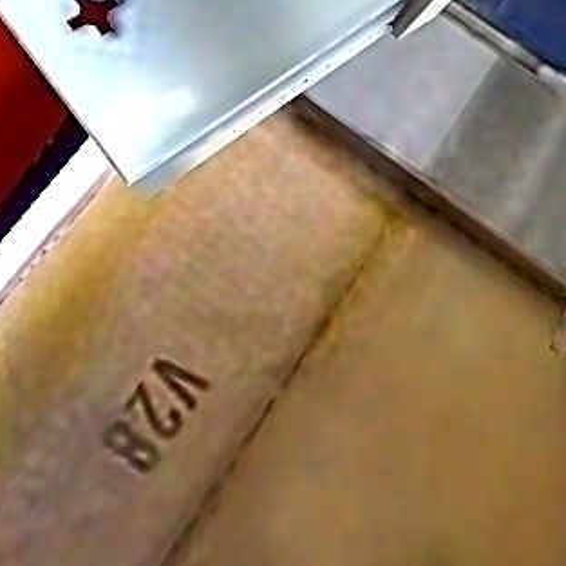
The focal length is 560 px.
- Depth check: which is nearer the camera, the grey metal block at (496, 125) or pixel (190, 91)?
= pixel (190, 91)
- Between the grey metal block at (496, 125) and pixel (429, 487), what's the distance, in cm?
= 17.2
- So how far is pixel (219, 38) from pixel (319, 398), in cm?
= 18.4
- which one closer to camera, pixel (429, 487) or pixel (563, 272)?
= pixel (563, 272)
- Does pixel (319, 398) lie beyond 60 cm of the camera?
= No
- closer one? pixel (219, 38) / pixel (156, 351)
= pixel (219, 38)
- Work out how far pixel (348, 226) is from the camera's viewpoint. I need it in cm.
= 28.0
